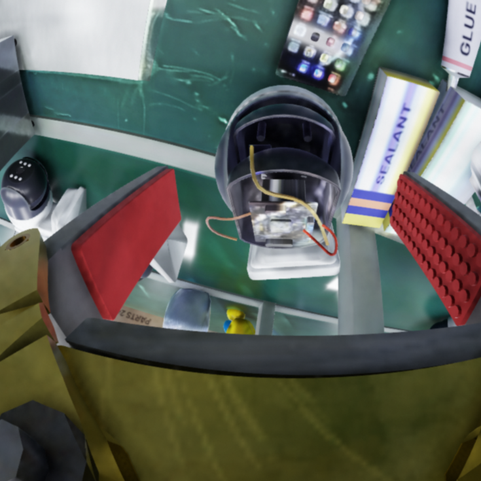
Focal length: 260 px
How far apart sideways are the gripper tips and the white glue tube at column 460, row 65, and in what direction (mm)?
173 mm right, approximately.

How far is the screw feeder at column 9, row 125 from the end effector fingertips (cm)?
roughly 44.8 cm

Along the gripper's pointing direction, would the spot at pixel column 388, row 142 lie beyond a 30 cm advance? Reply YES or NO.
NO

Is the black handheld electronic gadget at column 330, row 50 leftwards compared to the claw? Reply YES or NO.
NO

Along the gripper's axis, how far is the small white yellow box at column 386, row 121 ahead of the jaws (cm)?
Still 16.9 cm.

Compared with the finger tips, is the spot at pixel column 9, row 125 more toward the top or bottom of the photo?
The spot at pixel column 9, row 125 is nearer the top of the photo than the finger tips.

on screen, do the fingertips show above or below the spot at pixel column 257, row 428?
The fingertips appear above the spot at pixel column 257, row 428 in the image.

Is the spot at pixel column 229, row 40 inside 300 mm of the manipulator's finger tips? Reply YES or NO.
YES

